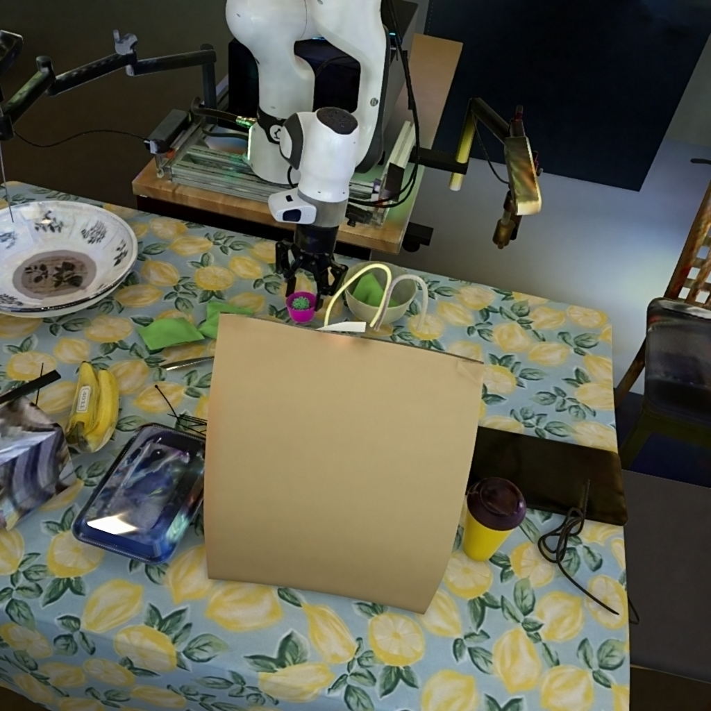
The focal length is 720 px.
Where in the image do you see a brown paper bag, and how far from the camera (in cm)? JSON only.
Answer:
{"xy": [381, 492], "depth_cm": 86.4}

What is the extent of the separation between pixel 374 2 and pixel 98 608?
3.095ft

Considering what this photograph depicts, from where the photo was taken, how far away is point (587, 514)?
1135 millimetres

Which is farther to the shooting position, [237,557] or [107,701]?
[107,701]

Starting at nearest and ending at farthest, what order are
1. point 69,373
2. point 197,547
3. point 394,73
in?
point 197,547, point 69,373, point 394,73

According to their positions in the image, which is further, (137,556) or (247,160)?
(247,160)

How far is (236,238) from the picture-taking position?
156.6 centimetres

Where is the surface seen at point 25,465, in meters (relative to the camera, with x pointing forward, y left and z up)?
(0.979, 0.450, -0.150)

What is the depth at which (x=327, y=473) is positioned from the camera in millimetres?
863

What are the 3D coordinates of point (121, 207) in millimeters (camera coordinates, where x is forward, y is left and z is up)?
(1600, 522, 329)

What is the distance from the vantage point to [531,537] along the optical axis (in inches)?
43.61

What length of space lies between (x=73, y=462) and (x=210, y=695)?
40.7cm

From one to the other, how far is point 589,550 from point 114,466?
0.731 metres

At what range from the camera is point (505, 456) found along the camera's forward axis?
1200 millimetres

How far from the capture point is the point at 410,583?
941 mm

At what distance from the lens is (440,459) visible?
842 millimetres

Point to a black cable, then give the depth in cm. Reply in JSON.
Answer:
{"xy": [566, 534], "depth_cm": 110.5}

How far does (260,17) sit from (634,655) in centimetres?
131.1

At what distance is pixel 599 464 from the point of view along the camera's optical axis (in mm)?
1210
